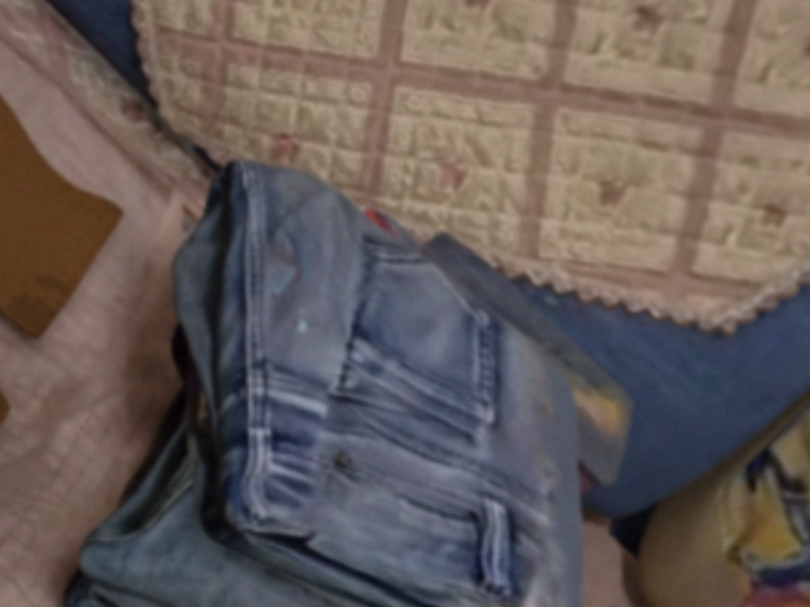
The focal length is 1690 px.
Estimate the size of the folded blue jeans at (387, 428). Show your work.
Actual size ≈ 28.4 cm
Endpoints: (174, 308), (582, 539)
Apparent size = √((582 - 174)² + (539 - 308)²) = 469 px
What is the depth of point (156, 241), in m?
1.23
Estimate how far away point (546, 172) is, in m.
1.24
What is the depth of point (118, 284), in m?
1.17
